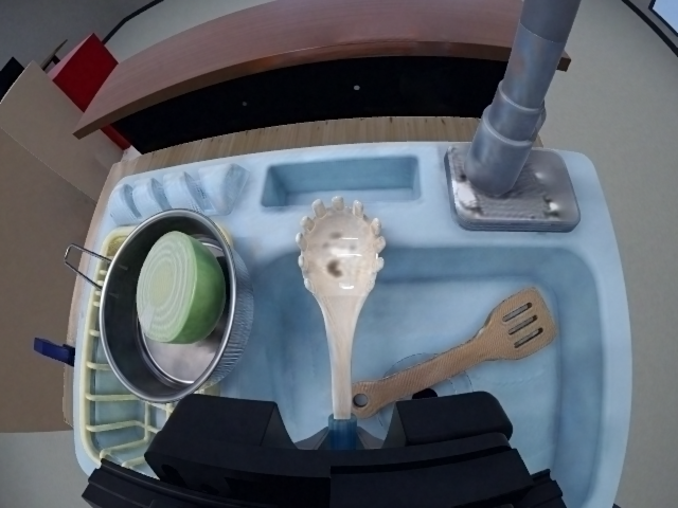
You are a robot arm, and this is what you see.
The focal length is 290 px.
**Question:** Which object lies further away from the lens, the spot at pixel (465,338) or the green toy vegetable located at (177,310)? Tell me briefly.
**Answer:** Probably the spot at pixel (465,338).

**Question:** What's the camera depth reading for the spaghetti spoon located at (334,266)? Tell me briefly.
**Answer:** That's 0.138 meters.

**Question:** How much distance separates the camera from the yellow dish rack located at (86,381)? Tell me briefly.
**Answer:** Roughly 0.148 meters.

**Question:** Give the depth of the brown wooden slotted spatula located at (503,342) relative to the camera. Tell me briefly.
**Answer:** It's about 0.167 meters away.

**Question:** i need the depth for the spot at pixel (590,328)
Tell me briefly.
**Answer:** The camera is 0.126 meters from the spot at pixel (590,328).

